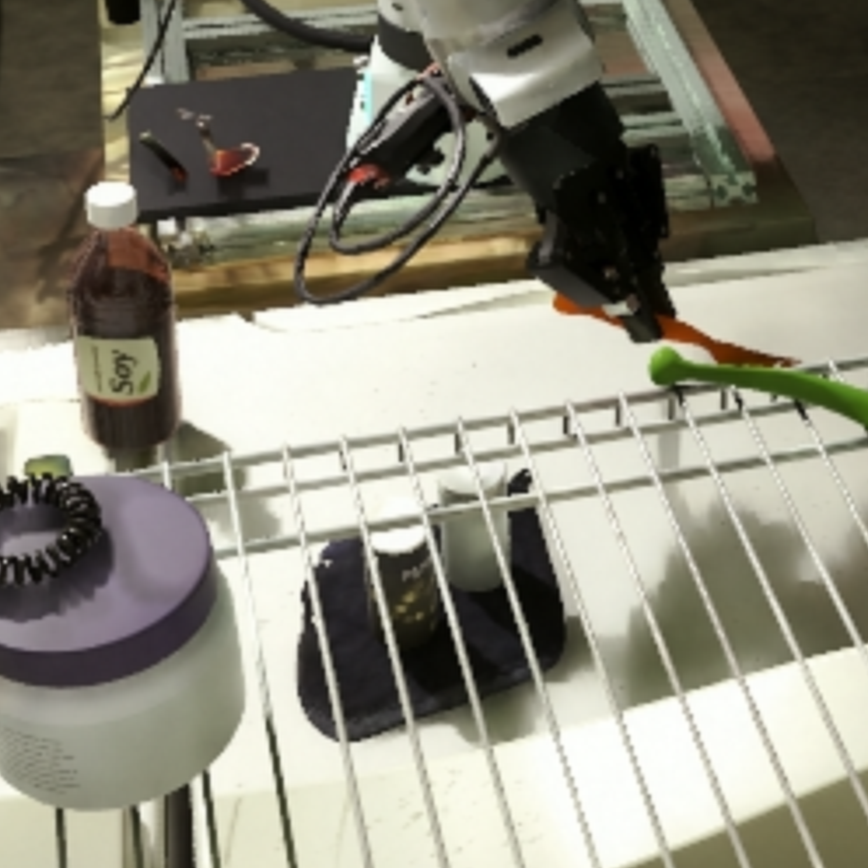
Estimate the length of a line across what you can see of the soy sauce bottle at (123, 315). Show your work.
Real size ≈ 6.5 cm
Opposite edges: (70, 320), (174, 312)
Size in the image = √((174 - 70)² + (320 - 312)²) = 104 px
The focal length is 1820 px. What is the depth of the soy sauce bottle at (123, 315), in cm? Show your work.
Depth = focal length × real size / size in the image = 1820 × 6.5 / 104 = 113.8 cm
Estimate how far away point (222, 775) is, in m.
1.028
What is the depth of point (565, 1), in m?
0.997
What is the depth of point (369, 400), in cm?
128.2
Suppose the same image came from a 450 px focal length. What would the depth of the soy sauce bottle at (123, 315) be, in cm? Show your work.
Depth = focal length × real size / size in the image = 450 × 6.5 / 104 = 28.1 cm
